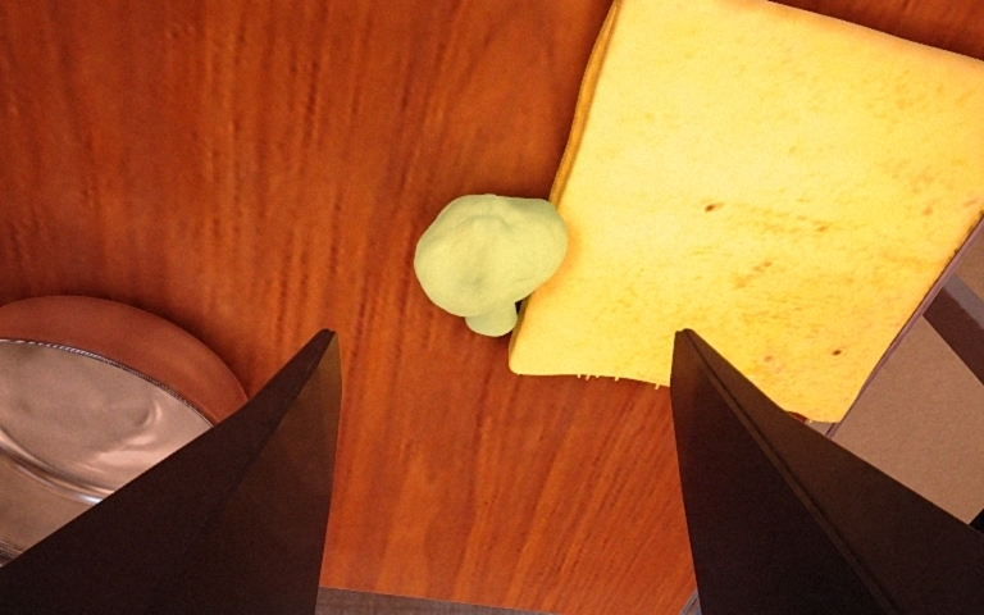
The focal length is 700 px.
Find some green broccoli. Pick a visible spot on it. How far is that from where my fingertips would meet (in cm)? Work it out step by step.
Where the fingertips would meet: at (505, 360), depth ≈ 12.1 cm
Green broccoli: at (499, 255), depth ≈ 15.6 cm
Forward = object depth − fingertip depth = 15.6 − 12.1 = 3.5 cm
Right of the fingertips ≈ -0.1 cm
Down from the fingertips ≈ -2.1 cm
Total distance = √(forward² + right² + down²) = √(3.5² + (-0.1)² + (-2.1)²) = 4.1 cm
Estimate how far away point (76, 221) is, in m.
0.180
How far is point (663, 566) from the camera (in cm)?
26.8
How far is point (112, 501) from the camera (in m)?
0.074
